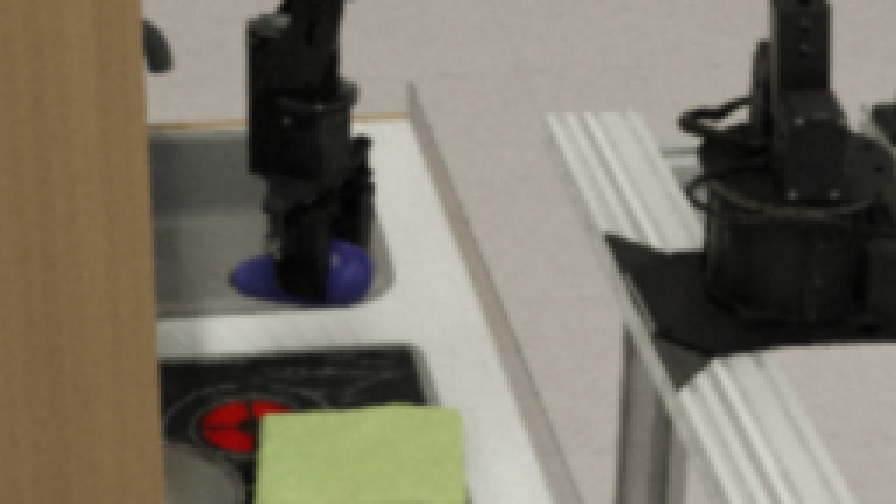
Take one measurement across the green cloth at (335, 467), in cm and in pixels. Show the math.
True size ~ 10.3 cm
Opposite edges: (255, 470), (461, 463)
Apparent size = sqrt((461 - 255)**2 + (470 - 463)**2) = 206 px
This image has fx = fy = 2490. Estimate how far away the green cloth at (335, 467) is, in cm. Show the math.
Depth = focal length * true size / apparent size = 2490 * 10.3 / 206 = 124.5 cm
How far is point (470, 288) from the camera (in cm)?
146.0
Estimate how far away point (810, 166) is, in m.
1.260
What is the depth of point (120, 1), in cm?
95.9
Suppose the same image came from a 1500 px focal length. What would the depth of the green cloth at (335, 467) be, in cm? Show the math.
Depth = focal length * true size / apparent size = 1500 * 10.3 / 206 = 75.0 cm
